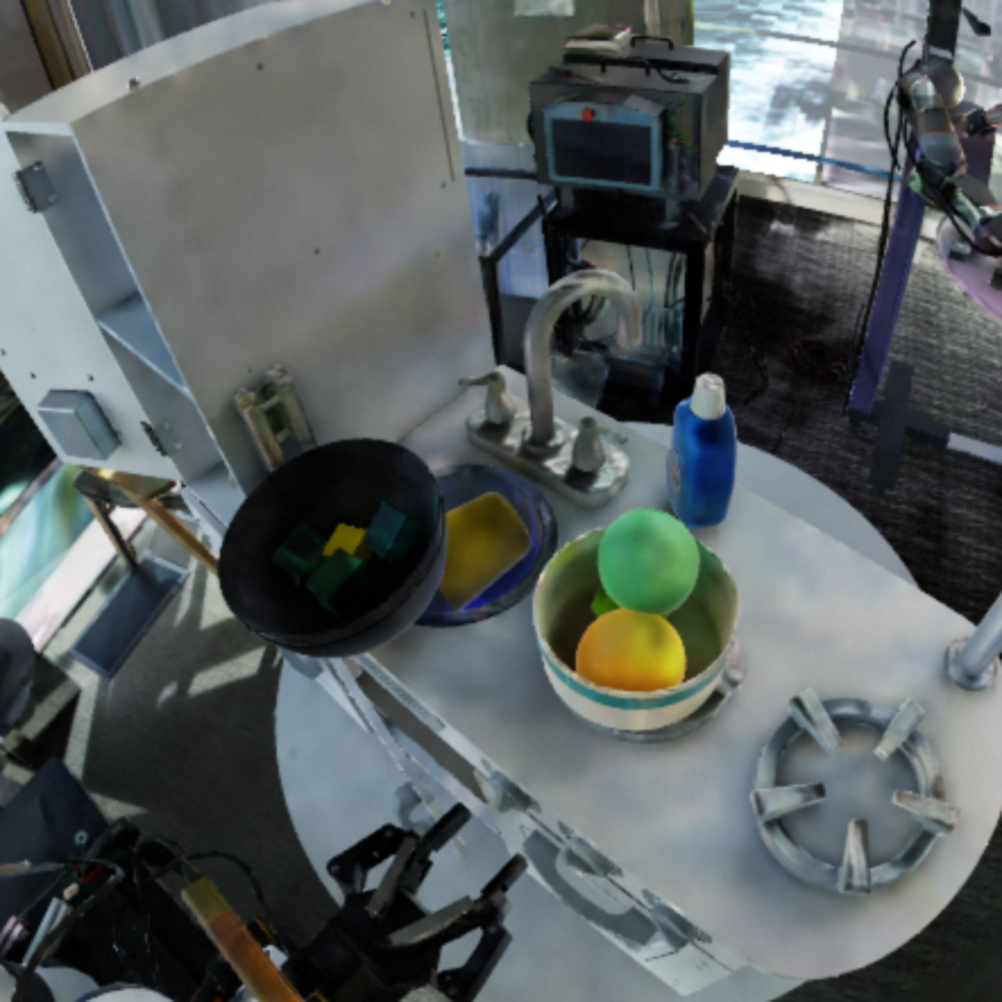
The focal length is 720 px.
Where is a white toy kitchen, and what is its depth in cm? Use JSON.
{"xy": [216, 180], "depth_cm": 39.3}
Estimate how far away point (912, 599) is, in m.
0.49
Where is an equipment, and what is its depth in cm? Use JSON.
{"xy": [617, 193], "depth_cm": 178.7}
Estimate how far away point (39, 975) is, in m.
0.53
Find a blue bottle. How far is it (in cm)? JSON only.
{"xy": [703, 477], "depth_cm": 50.4}
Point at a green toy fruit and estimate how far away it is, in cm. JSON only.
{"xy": [631, 561], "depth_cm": 39.7}
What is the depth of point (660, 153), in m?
1.55
